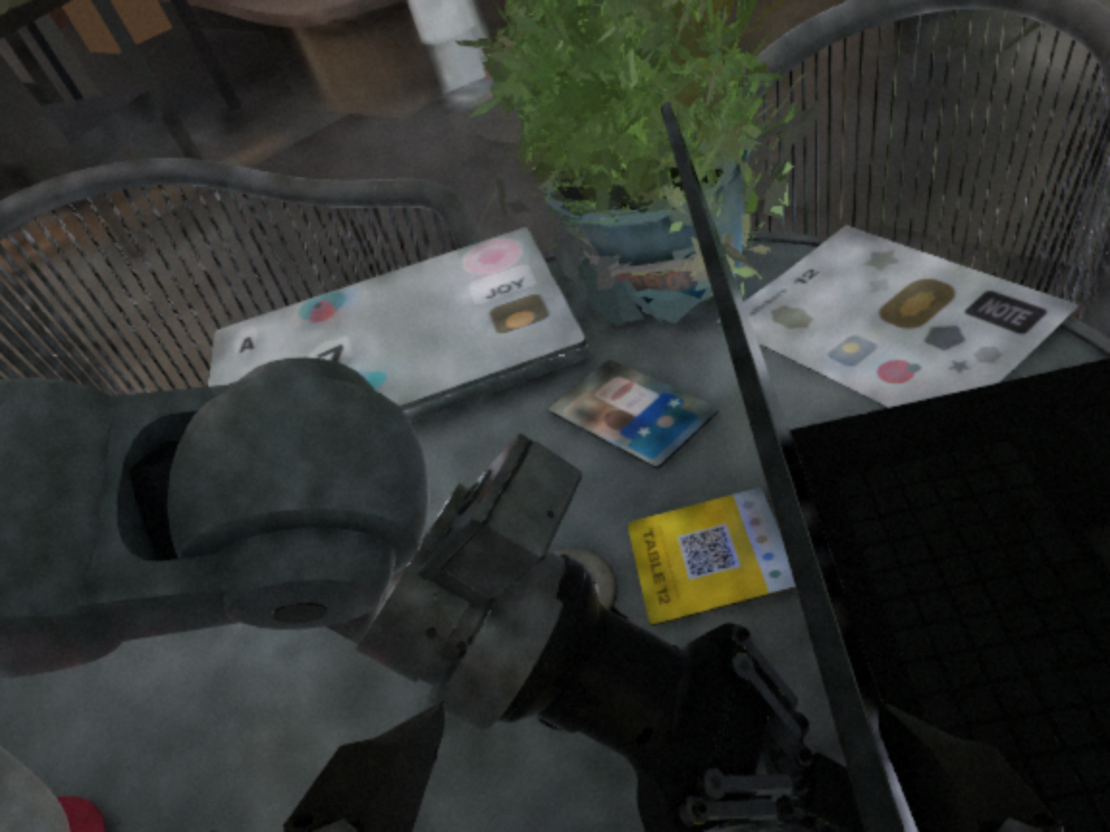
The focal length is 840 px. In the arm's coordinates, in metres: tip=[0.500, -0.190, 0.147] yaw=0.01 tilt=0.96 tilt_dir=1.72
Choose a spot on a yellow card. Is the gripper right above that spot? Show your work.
Yellow card: pixel (694, 551)
Spot straight below the gripper: below the image
Gap right in the image ~ -0.013 m
Gap up in the image ~ 0.219 m
Image right, in the arm's axes = (cos(yaw), sin(yaw)) = (cos(0.01), sin(0.01)) = (1.000, 0.010)
Image up, in the arm's axes = (-sin(yaw), cos(yaw)) = (-0.010, 1.000)
Move = gap right * image right + gap up * image up = -0.013 * (1.000, 0.010) + 0.219 * (-0.010, 1.000) = (-0.015, 0.219) m
Target = tip + move = (0.500, -0.190) + (-0.015, 0.219) = (0.485, 0.029) m
Length of the move = sqrt((-0.015)**2 + 0.219**2) = 0.220 m
Lined up (within 0.02 m)? 0.220 >= 0.02, so no
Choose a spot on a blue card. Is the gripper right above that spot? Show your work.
Blue card: pixel (663, 428)
Spot straight below the gripper: below the image
Gap right in the image ~ -0.029 m
Gap up in the image ~ 0.332 m
Image right, in the arm's axes = (cos(yaw), sin(yaw)) = (cos(0.01), sin(0.01)) = (1.000, 0.010)
Image up, in the arm's axes = (-sin(yaw), cos(yaw)) = (-0.010, 1.000)
Move = gap right * image right + gap up * image up = -0.029 * (1.000, 0.010) + 0.332 * (-0.010, 1.000) = (-0.032, 0.332) m
Target = tip + move = (0.500, -0.190) + (-0.032, 0.332) = (0.468, 0.142) m
Length of the move = sqrt((-0.032)**2 + 0.332**2) = 0.334 m
Lined up (within 0.02 m)? 0.334 >= 0.02, so no
